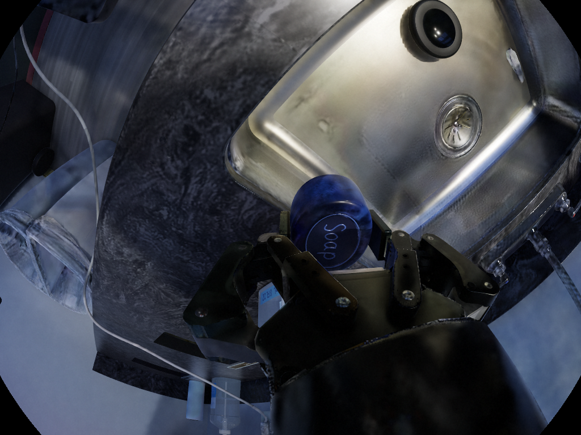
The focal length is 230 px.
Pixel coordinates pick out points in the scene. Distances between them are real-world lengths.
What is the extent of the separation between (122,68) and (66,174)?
0.537 m

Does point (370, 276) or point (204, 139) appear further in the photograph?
point (204, 139)

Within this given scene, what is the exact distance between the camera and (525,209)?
0.242 meters

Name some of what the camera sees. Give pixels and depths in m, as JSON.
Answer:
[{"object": "sink strainer", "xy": [463, 127], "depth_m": 0.315}, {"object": "faucet", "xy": [497, 258], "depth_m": 0.282}, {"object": "white cable", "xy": [78, 116], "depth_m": 0.306}]

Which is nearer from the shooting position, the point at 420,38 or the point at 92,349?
the point at 420,38

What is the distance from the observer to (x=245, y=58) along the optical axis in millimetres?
128

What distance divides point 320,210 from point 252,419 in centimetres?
94.0

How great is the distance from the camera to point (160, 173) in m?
0.179

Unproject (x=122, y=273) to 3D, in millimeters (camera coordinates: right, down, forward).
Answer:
(-251, 83, 268)

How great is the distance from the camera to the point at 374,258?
1.059ft

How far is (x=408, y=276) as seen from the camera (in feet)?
0.266

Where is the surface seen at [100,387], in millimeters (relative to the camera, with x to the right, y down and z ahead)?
(-856, 769, 559)

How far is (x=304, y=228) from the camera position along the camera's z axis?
13.6 cm

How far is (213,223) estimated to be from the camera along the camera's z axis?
0.219 meters

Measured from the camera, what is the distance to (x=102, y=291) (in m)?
0.306

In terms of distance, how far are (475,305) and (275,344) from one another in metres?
0.088

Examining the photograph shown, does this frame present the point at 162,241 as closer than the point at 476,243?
Yes

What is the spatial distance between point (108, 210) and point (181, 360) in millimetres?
599
